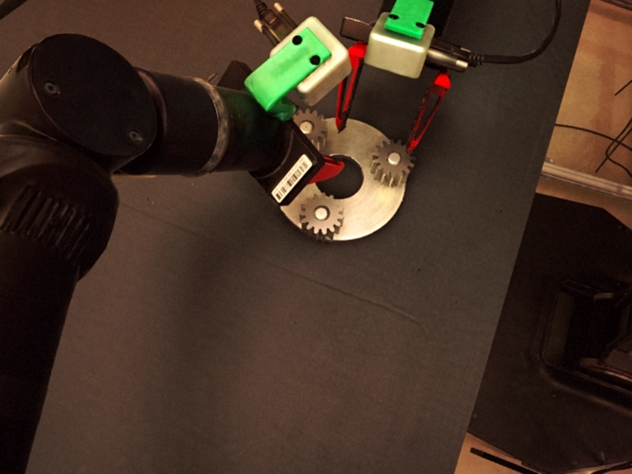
distance from camera to the silver gear near 306,220 - 44.1 centimetres.
distance from camera to the surface at 393,275 - 46.1 centimetres.
distance from camera to the surface at 51,265 - 19.6 centimetres.
distance from camera to the surface at 588,243 - 108.1 centimetres.
